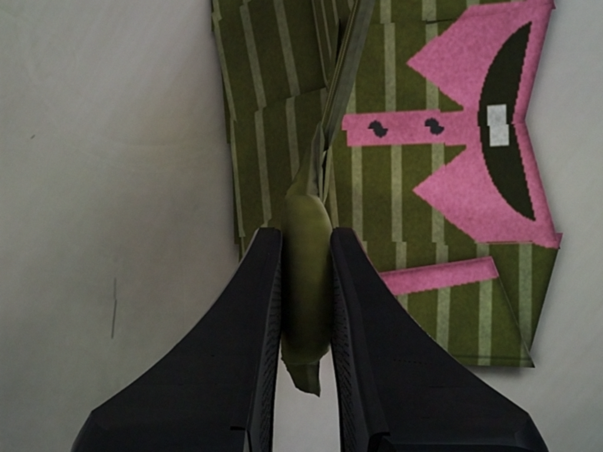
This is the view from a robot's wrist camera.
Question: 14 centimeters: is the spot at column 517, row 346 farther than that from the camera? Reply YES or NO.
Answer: YES.

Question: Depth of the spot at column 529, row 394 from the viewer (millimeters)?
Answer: 316 millimeters.

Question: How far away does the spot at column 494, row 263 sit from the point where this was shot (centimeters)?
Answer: 30 centimeters.

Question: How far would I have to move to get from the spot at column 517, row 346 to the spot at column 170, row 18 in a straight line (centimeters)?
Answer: 32 centimeters.

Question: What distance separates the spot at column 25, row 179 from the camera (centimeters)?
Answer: 36 centimeters.

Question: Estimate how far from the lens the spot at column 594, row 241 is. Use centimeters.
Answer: 30 centimeters.

